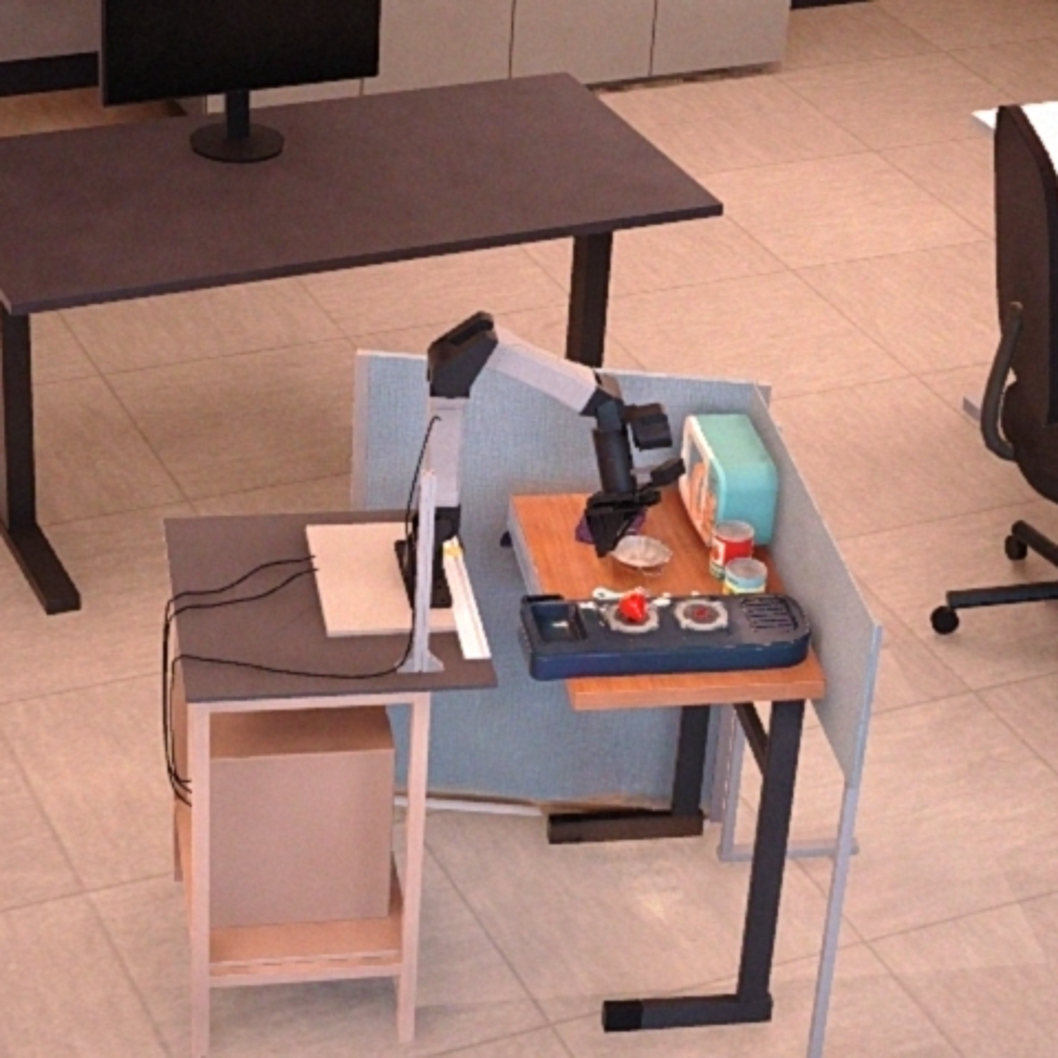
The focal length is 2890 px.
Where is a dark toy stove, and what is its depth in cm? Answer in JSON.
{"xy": [772, 642], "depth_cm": 445.3}
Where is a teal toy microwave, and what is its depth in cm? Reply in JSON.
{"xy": [717, 490], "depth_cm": 469.7}
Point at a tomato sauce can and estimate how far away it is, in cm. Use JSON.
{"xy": [739, 541], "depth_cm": 464.0}
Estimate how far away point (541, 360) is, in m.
4.434
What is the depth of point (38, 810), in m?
5.224
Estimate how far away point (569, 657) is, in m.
4.389
